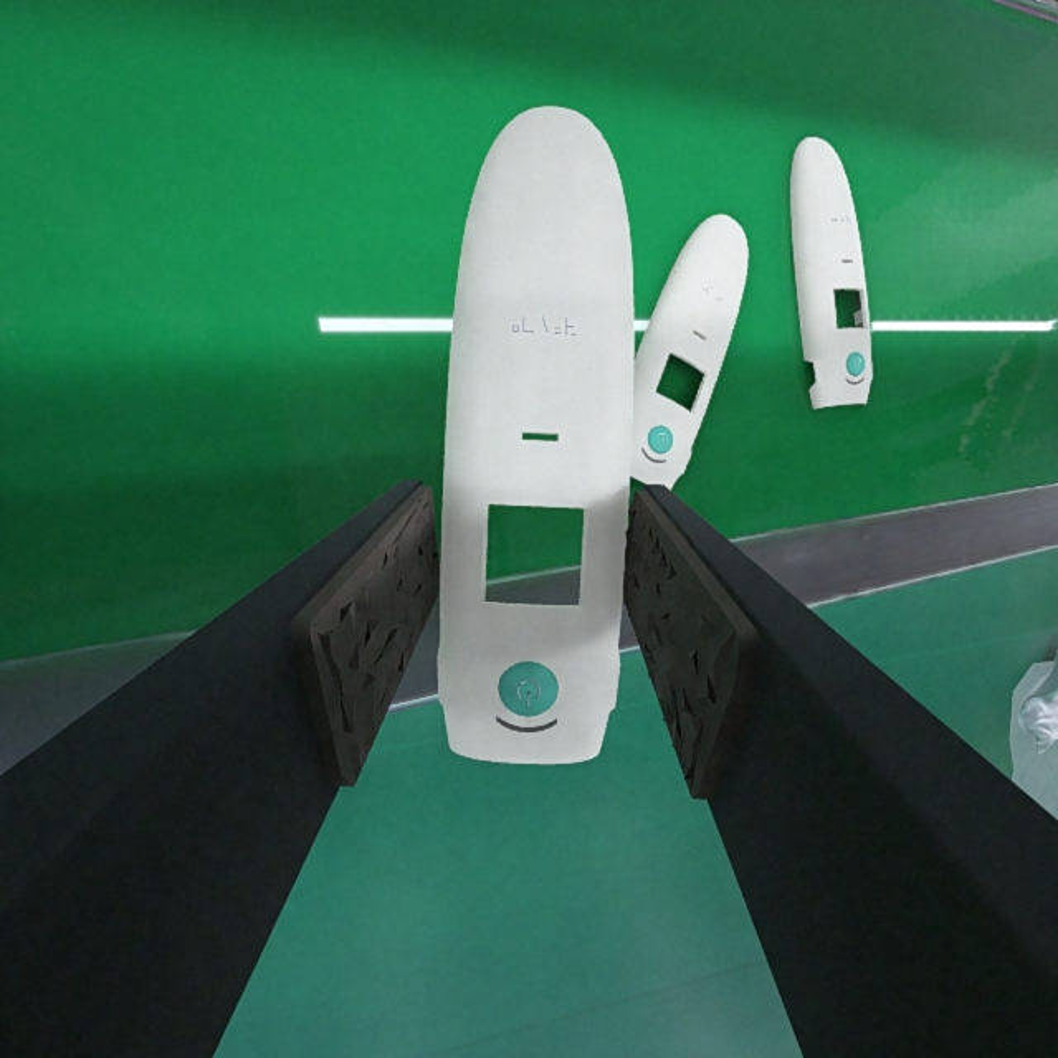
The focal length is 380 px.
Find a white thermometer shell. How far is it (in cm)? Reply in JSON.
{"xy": [571, 219], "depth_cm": 7.3}
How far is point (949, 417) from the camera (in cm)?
22.5
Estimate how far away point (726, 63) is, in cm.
18.4
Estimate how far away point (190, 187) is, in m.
0.129
